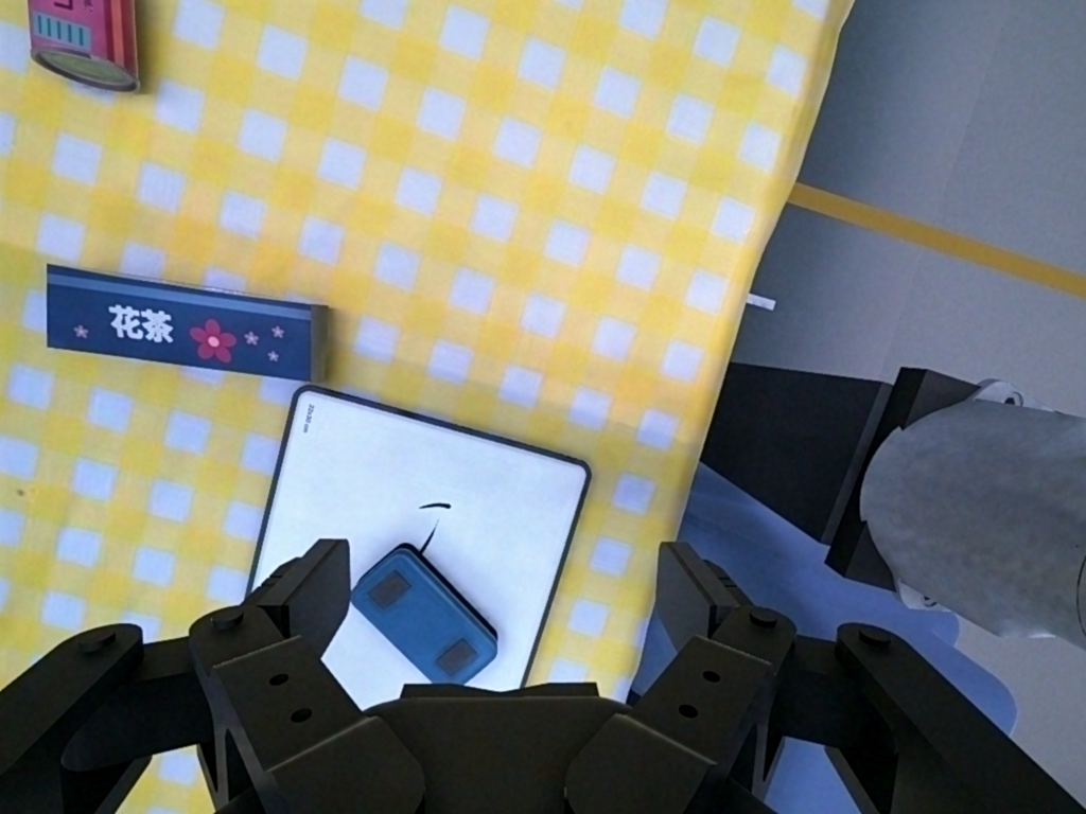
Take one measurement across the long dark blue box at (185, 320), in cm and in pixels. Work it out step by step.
Physical span ≈ 5.6 cm
Opposite edges: (180, 364), (190, 283)
Span in the image = √((190 - 180)² + (364 - 283)²) = 82 px
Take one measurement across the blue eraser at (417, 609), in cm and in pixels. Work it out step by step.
Physical span ≈ 11.5 cm
Opposite edges: (373, 565), (479, 671)
Span in the image = √((479 - 373)² + (671 - 565)²) = 150 px
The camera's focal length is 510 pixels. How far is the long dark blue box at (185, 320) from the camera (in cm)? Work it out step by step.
Distance from the camera = focal length · physical span / span in the image = 510 · 5.6 / 82 = 34.8 cm
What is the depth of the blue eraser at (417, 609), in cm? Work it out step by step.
Distance from the camera = focal length · physical span / span in the image = 510 · 11.5 / 150 = 39.1 cm
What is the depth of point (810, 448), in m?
0.466
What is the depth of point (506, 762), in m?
0.066
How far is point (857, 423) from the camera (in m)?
0.417
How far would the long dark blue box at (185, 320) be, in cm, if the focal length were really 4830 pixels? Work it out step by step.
Distance from the camera = focal length · physical span / span in the image = 4830 · 5.6 / 82 = 329.9 cm
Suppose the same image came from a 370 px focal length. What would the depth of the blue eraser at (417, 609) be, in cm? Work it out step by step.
Distance from the camera = focal length · physical span / span in the image = 370 · 11.5 / 150 = 28.4 cm
